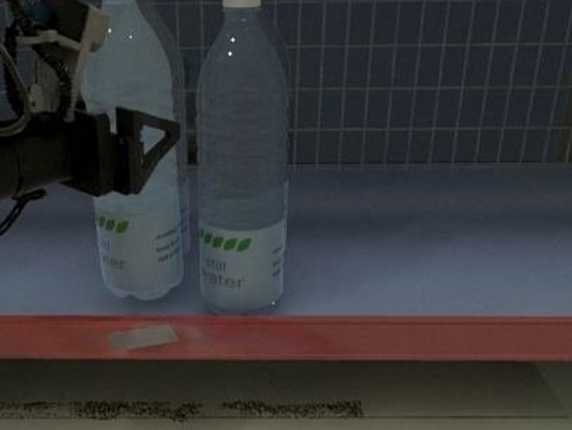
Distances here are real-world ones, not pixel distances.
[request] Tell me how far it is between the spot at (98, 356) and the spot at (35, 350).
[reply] The spot at (35, 350) lies at a distance from the spot at (98, 356) of about 0.057 m.
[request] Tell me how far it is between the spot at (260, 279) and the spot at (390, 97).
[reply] The spot at (390, 97) lies at a distance from the spot at (260, 279) of about 0.458 m.
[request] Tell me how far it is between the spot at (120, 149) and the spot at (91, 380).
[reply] The spot at (91, 380) lies at a distance from the spot at (120, 149) of about 0.307 m.
